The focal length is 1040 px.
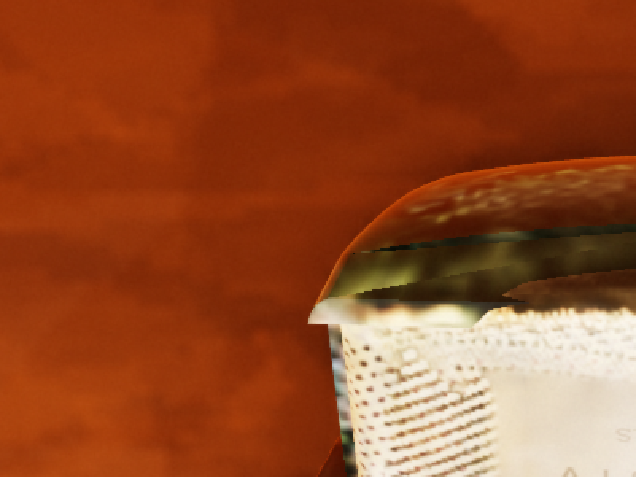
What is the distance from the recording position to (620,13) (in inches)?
3.66

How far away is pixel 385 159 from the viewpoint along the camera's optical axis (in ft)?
0.35

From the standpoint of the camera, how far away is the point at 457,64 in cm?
10.0

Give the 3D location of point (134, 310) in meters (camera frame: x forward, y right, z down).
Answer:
(0.123, -0.019, 0.007)

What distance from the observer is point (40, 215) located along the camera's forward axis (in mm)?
120

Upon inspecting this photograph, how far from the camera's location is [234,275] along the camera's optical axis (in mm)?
117

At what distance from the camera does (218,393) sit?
0.12m

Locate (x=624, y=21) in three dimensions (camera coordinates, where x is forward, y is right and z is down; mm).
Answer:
(93, 28, -20)

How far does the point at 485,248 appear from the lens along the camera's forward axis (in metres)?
0.06

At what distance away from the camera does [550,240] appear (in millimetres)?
63

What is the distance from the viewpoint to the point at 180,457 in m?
0.13

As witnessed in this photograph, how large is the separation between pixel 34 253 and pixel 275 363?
0.03 meters

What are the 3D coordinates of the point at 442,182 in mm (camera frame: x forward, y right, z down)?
(76, 9, -4)
